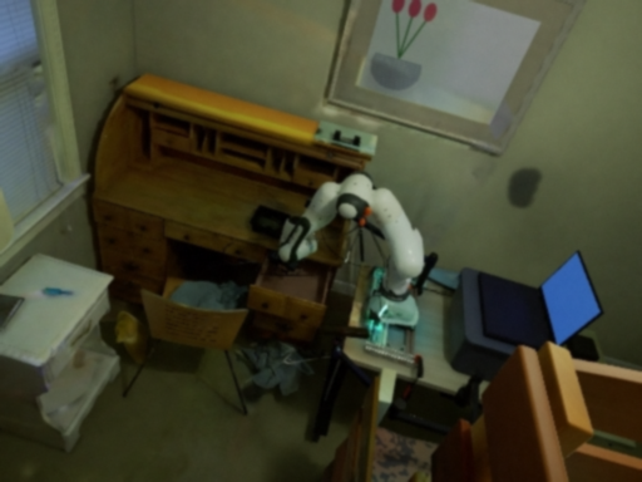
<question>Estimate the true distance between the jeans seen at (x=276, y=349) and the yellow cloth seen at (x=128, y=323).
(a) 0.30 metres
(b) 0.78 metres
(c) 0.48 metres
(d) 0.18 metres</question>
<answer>(b)</answer>
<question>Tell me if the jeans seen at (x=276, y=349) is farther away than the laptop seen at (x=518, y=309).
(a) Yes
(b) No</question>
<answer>(a)</answer>
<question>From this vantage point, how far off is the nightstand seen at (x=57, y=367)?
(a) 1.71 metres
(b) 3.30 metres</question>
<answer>(a)</answer>
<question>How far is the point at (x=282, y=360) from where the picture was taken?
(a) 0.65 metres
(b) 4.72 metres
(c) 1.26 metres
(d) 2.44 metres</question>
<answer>(d)</answer>
